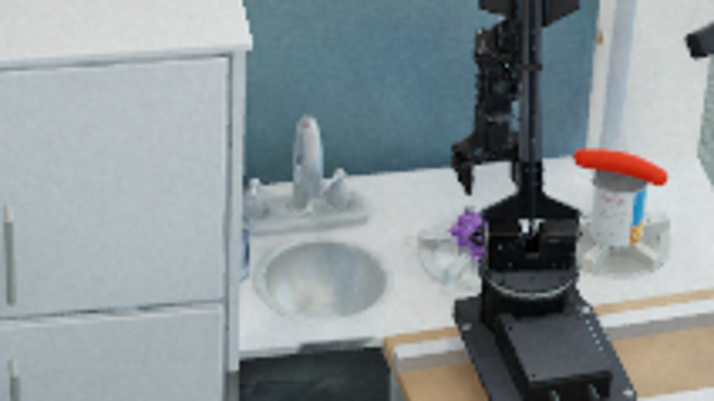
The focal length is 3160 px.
Depth estimate for the red sausage at 607,156, please. Round it.
12 ft.
In this picture, how far from the camera is pixel 432,197? Round it.
12 ft.
Tell me the distance from the camera to pixel 412,298. Round it.
12 ft.
How far into the scene is pixel 42,365, counting from the camera? Round it.
11 ft.
need distance pixel 42,365 to the red sausage at 607,156
Round it.
2 ft.
